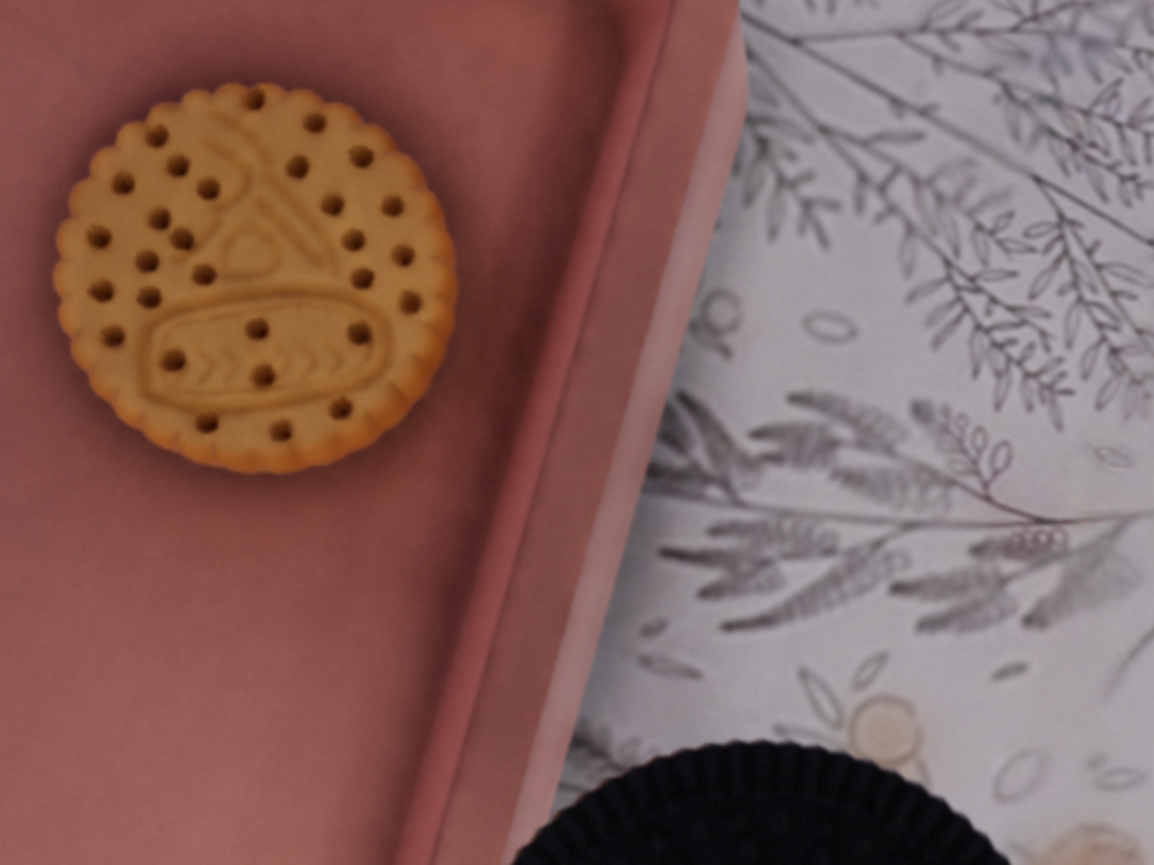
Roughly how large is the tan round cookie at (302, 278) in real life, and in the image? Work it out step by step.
True span ~ 4.9 cm
Opposite edges: (53, 278), (457, 278)
Apparent span = 457 - 53 = 404 px
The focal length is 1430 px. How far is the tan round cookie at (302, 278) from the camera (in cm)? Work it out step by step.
Distance from the camera = focal length * true span / apparent span = 1430 * 4.9 / 404 = 17.3 cm
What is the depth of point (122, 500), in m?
0.186
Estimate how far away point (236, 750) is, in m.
0.185
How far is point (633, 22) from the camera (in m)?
0.190
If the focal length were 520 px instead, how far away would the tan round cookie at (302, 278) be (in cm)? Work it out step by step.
Distance from the camera = focal length * true span / apparent span = 520 * 4.9 / 404 = 6.3 cm
